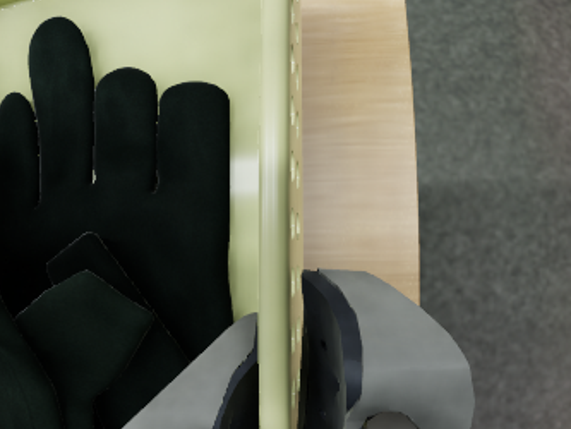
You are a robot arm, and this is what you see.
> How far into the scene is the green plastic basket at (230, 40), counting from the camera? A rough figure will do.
17 centimetres
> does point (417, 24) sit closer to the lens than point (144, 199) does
no
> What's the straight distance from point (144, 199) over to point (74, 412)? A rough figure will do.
7 centimetres
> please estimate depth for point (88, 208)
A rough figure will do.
16 centimetres
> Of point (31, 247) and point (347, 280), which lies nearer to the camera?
point (347, 280)
